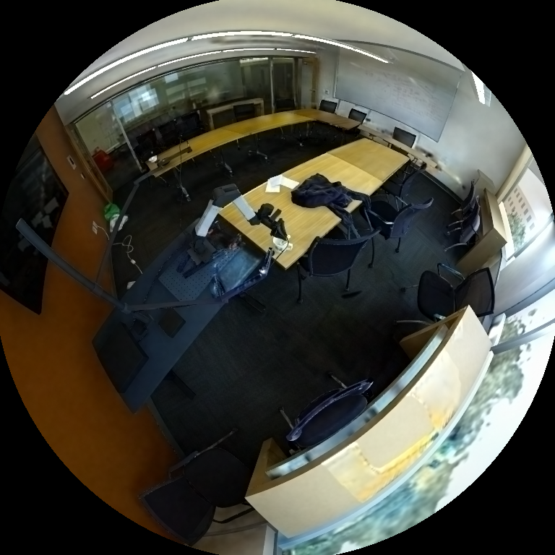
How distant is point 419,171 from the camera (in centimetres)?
156.1

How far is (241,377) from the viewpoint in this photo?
5.002 ft

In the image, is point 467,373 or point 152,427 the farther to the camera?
point 152,427

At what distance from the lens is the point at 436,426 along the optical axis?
0.531 m

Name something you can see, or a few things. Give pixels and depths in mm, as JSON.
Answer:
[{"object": "chair", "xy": [223, 482], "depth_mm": 737}, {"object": "dark blue jacket", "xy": [313, 196], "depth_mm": 1390}]

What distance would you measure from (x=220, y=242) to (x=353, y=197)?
3.771 ft

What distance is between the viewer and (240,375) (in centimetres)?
153.4

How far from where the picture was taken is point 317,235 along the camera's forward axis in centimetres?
129.7

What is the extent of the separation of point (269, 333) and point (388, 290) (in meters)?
1.329

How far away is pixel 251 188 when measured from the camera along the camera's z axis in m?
2.729

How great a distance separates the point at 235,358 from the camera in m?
1.606

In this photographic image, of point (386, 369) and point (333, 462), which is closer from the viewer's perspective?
point (333, 462)

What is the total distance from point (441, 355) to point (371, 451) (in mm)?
592

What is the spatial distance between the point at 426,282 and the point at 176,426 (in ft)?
8.618

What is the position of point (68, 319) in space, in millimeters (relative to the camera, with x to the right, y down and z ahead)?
(-1669, 331, 884)

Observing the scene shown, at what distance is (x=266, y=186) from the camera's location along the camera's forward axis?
62.26 inches

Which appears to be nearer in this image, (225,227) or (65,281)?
(65,281)

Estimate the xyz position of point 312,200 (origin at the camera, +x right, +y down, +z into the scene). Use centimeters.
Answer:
(26.7, -58.6, 139.3)
